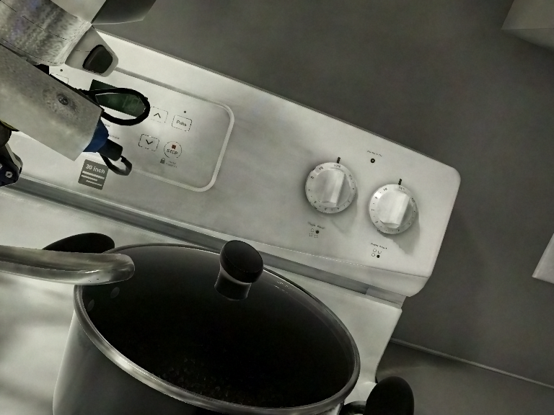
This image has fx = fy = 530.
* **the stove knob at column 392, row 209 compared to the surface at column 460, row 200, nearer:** The stove knob at column 392, row 209.
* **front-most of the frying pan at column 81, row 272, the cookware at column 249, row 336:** The frying pan.
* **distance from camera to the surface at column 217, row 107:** 55.1 centimeters.
